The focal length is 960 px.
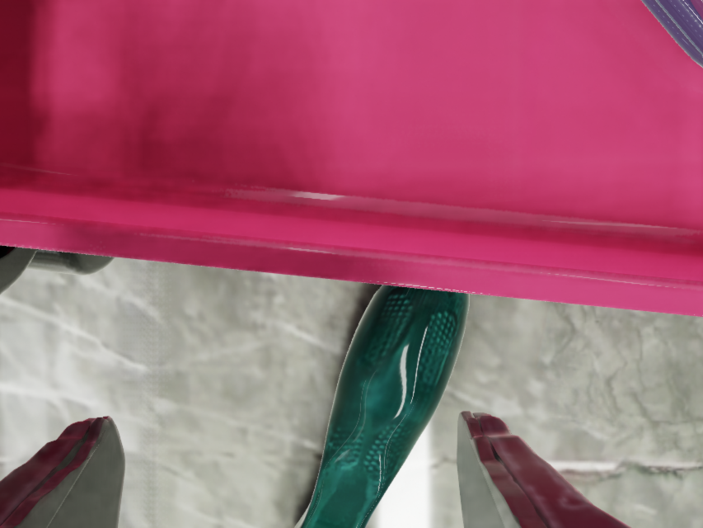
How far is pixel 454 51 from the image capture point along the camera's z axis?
0.612 ft

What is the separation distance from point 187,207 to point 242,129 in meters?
0.02

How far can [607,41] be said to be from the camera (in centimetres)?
18.4

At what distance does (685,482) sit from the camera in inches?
10.34

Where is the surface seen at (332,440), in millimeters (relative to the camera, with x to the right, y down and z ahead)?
(-5, 45, 248)

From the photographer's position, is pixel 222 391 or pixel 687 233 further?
pixel 222 391

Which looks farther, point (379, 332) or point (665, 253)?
point (379, 332)

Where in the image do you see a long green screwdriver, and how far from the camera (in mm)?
(422,322), 237 mm

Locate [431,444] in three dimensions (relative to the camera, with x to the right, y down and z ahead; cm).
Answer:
(2.2, 5.0, 26.8)

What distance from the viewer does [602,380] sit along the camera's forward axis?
262 millimetres

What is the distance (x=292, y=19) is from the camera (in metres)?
0.19

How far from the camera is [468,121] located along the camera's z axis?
0.615 feet

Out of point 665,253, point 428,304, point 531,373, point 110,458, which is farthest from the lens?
point 531,373

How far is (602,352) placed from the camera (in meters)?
0.26

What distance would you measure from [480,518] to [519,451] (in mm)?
12

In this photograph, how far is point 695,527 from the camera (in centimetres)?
26.3

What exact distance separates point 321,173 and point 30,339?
12.6cm

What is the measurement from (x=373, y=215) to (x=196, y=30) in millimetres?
51
